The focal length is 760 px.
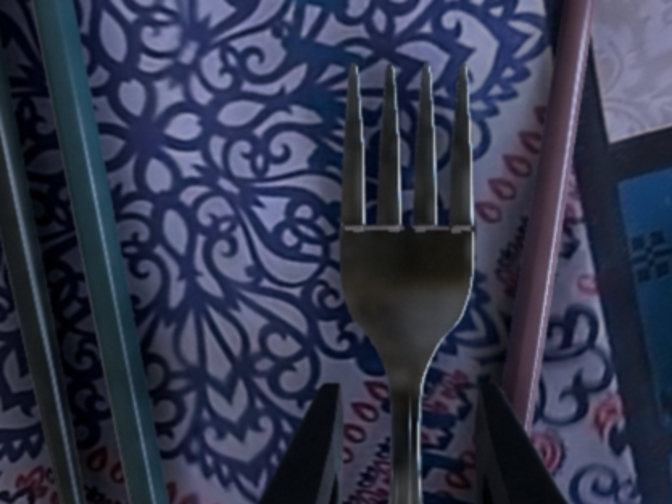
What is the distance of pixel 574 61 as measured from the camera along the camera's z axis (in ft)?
0.429

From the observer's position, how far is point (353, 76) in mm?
131

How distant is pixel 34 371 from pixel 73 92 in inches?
2.06

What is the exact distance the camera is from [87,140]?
0.137 meters

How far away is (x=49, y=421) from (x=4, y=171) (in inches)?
1.87

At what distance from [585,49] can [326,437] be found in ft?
0.263

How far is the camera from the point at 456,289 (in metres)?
0.143

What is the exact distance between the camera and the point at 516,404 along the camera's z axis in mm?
143

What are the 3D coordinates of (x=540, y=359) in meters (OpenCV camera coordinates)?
(0.040, 0.021, 0.143)

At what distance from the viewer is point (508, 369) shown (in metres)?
0.144

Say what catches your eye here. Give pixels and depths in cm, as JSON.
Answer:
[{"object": "metal fork", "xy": [426, 277], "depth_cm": 14.4}, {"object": "teal chopstick", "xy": [81, 185], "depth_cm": 13.8}, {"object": "pink chopstick", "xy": [539, 250], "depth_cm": 13.7}, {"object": "dark green chopstick", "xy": [5, 195], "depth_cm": 13.9}]

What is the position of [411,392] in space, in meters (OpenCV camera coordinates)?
(0.014, 0.027, 0.142)

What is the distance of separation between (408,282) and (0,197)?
0.245 ft

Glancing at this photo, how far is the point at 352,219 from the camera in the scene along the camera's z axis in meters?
0.142

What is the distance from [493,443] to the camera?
11.0 cm
